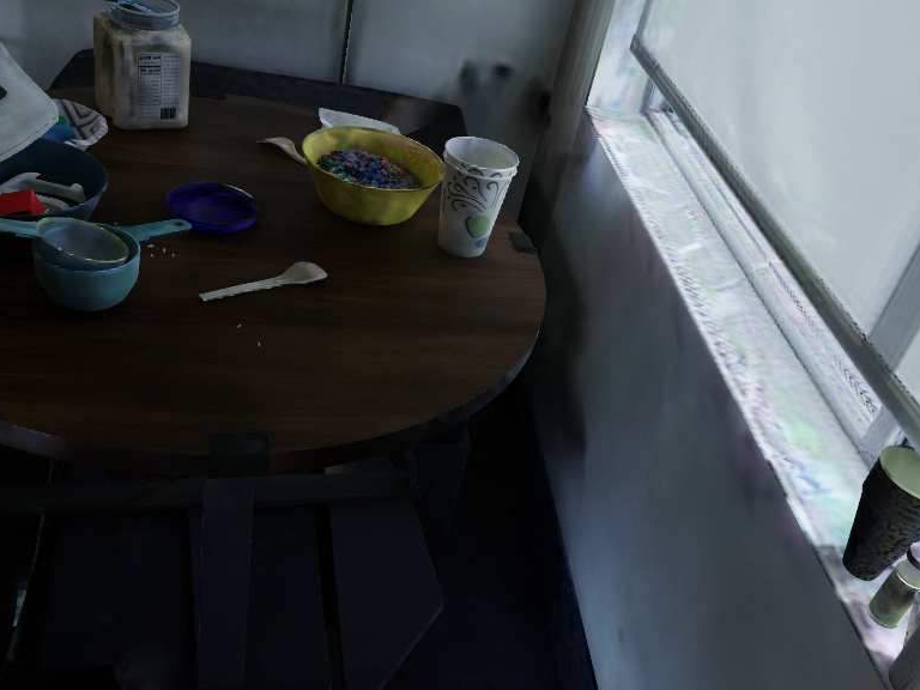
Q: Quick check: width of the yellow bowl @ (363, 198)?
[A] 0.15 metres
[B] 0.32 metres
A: [A]
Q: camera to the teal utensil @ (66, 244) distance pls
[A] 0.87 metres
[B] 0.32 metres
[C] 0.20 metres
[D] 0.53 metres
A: [A]
